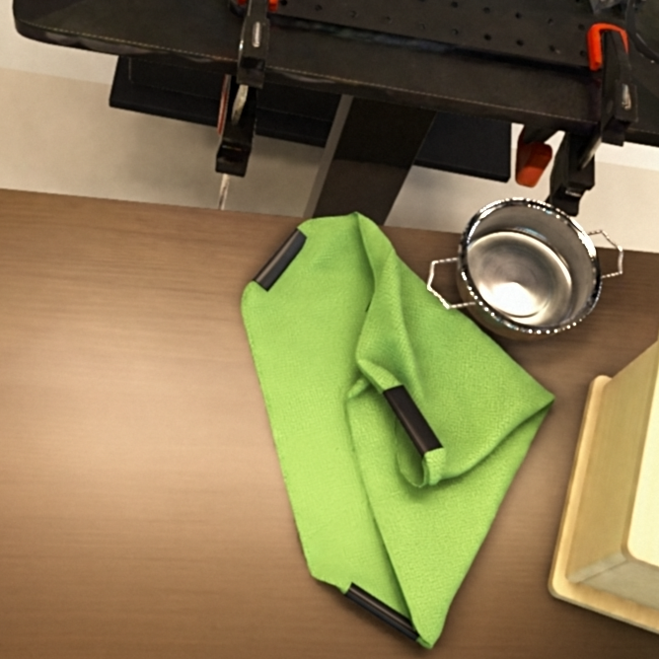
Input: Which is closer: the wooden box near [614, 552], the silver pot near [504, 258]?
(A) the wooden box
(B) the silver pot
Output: A
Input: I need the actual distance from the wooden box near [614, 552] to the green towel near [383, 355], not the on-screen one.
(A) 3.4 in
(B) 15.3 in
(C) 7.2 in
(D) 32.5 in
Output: C
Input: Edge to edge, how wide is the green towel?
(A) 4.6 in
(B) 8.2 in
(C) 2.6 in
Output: B
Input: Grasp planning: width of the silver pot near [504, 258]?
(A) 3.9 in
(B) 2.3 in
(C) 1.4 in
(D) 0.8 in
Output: A
